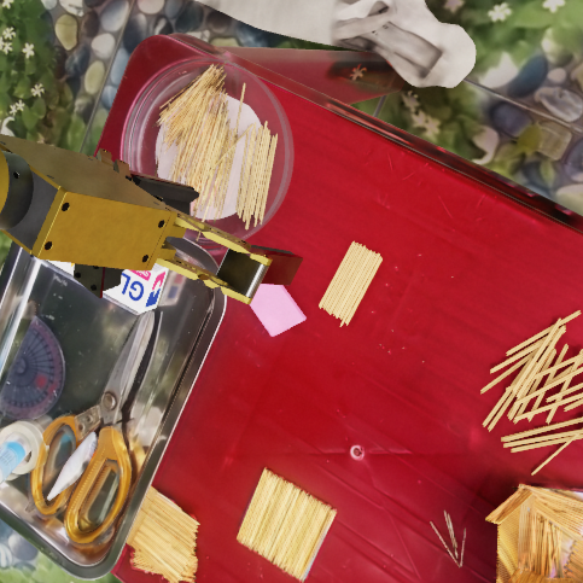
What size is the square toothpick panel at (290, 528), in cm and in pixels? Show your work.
Physical span ≈ 6.4 cm
Edge pixels: (250, 504), (319, 546)
Span in pixels = √((319 - 250)² + (546 - 504)²) = 81 px
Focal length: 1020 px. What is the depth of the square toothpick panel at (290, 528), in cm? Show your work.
Depth = focal length × physical span / span in pixels = 1020 × 6.4 / 81 = 80.6 cm
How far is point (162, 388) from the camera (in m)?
0.834
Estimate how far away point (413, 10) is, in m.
1.149
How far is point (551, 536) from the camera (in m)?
0.680
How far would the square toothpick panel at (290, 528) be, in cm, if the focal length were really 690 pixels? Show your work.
Depth = focal length × physical span / span in pixels = 690 × 6.4 / 81 = 54.5 cm
